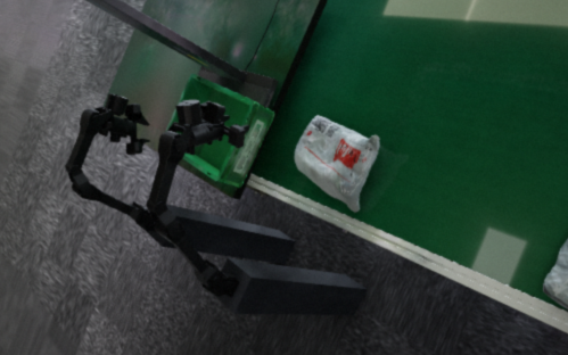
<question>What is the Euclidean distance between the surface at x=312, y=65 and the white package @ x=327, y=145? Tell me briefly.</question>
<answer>Around 0.38 meters.</answer>
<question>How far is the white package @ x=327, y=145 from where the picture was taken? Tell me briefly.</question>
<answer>Roughly 1.52 meters from the viewpoint.</answer>
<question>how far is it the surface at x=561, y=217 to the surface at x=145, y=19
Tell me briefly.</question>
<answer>Estimated: 1.27 meters.</answer>
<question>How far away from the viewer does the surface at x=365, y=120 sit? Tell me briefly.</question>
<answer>Its depth is about 1.52 meters.</answer>
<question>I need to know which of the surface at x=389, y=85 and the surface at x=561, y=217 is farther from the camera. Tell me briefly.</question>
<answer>The surface at x=389, y=85, by depth.</answer>
